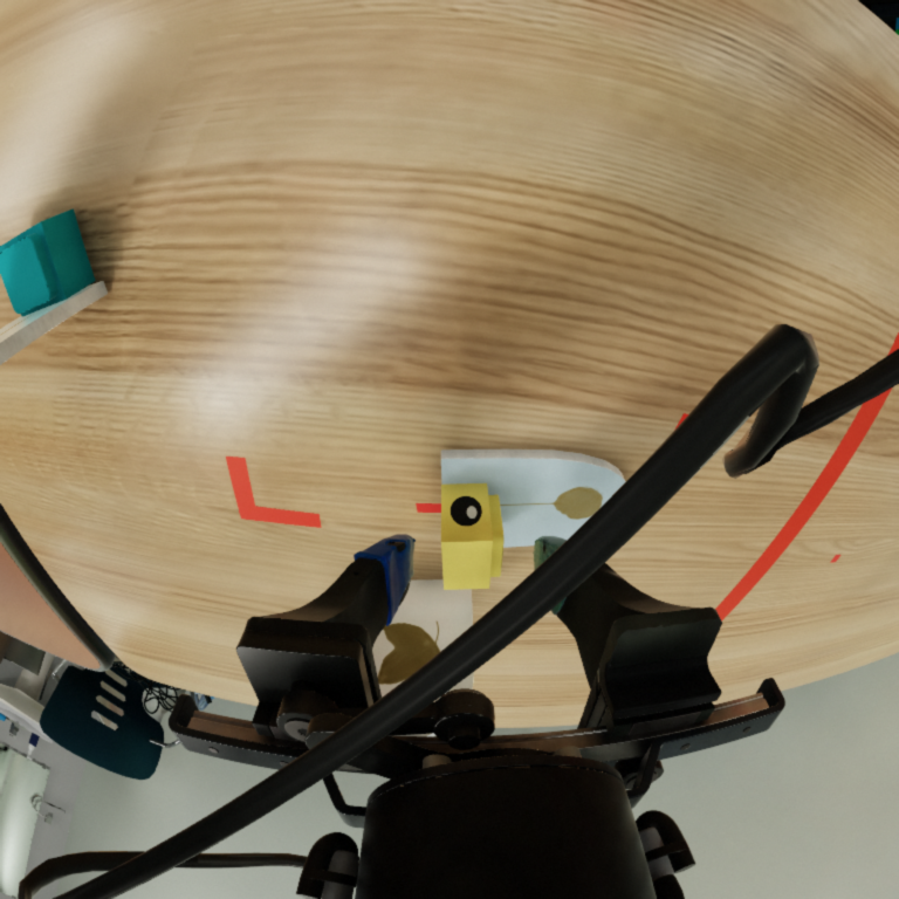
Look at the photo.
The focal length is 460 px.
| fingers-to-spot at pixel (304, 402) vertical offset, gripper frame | 54 mm up. |
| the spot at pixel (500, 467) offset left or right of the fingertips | 11 mm right. |
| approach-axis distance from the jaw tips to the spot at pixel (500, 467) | 15 mm. |
